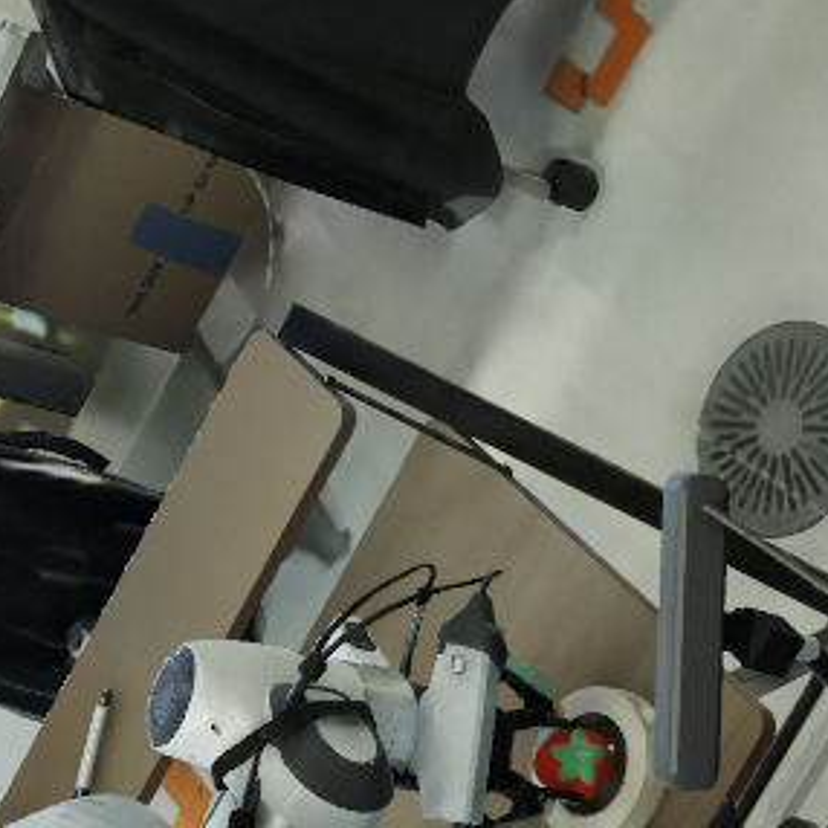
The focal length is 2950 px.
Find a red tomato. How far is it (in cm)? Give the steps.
Location: (568, 754)
Edges: (539, 750), (608, 769)
Size in pixels = √((608 - 539)² + (769 - 750)²) = 72 px
True size ≈ 5.2 cm
Distance = focal length · true size / size in pixels = 2950 · 5.2 / 72 = 213.1 cm
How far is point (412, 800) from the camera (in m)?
2.309
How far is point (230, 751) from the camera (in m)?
1.899
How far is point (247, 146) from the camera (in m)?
3.003
